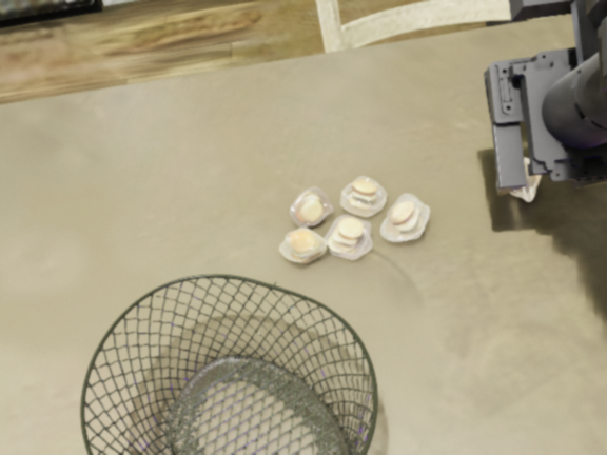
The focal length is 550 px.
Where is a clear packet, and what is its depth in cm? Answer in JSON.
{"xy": [410, 209], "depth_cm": 50.9}
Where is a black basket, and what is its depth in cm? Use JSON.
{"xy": [330, 422], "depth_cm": 43.6}
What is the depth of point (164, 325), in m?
0.521
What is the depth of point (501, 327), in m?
0.464
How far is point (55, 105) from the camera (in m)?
0.770
